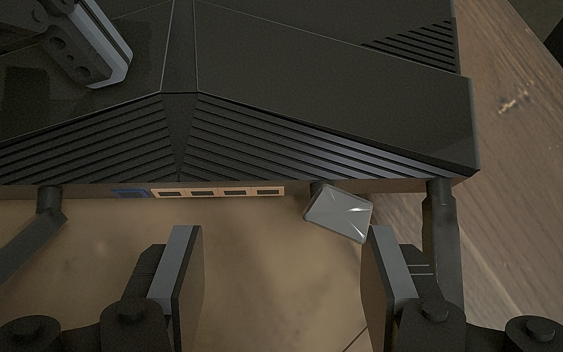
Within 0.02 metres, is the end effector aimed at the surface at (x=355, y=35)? No
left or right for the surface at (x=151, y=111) To center on the surface at (x=151, y=111), the arm must translate left.
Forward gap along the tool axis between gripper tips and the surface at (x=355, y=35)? In the gripper's forward direction, the gap from the tips to the surface at (x=355, y=35) measures 16.3 centimetres.
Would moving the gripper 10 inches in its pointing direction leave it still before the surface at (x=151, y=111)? No
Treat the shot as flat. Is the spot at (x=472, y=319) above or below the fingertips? In the shot, the spot at (x=472, y=319) is below the fingertips.
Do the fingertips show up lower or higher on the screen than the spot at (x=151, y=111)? In the picture, the fingertips appear lower than the spot at (x=151, y=111).
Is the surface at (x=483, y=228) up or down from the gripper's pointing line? To aim directly at the surface at (x=483, y=228), the end effector must shift, in its own frame, down.
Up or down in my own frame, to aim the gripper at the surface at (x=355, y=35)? To aim directly at the surface at (x=355, y=35), the end effector must shift, in its own frame, up.
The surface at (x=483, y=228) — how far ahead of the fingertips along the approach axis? The gripper's remaining advance to be level with the surface at (x=483, y=228) is 18.2 centimetres.
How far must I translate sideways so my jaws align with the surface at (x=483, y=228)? Centering the tool tip on the surface at (x=483, y=228) calls for a sideways translation of 11.2 centimetres to the right.
